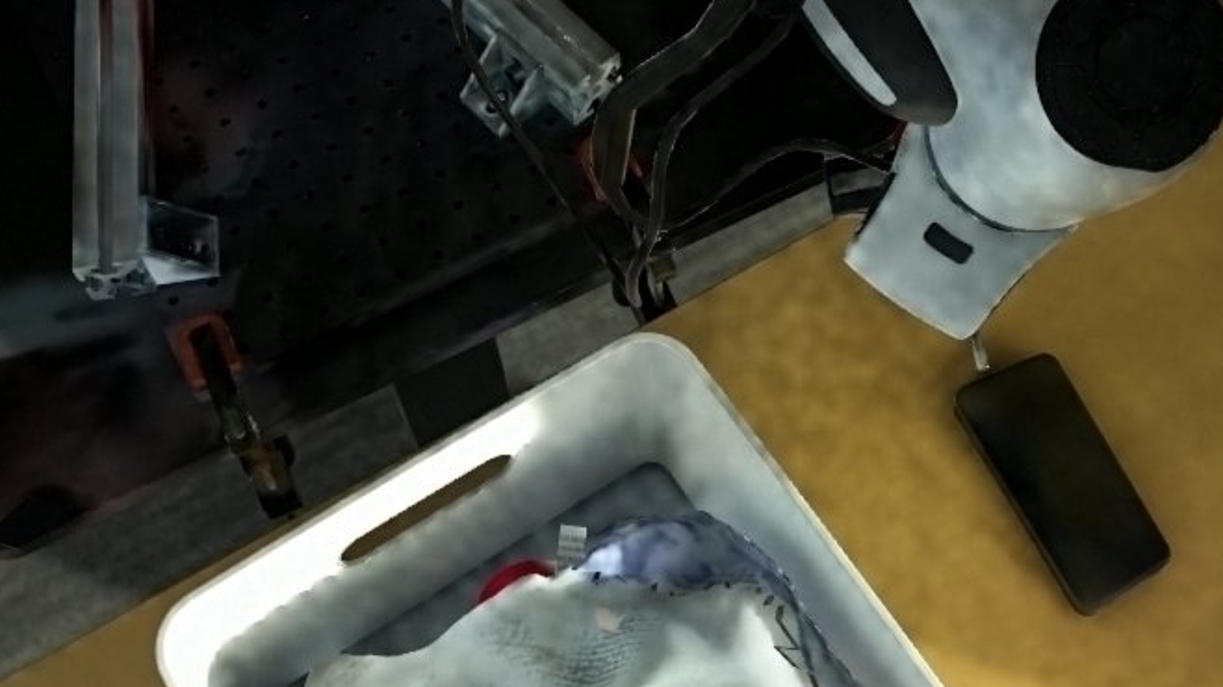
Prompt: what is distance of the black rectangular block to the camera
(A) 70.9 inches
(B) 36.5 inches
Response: B

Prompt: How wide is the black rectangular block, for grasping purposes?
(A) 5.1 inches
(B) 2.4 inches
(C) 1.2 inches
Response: B

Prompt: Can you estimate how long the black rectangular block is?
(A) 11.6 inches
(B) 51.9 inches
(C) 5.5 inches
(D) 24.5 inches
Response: C

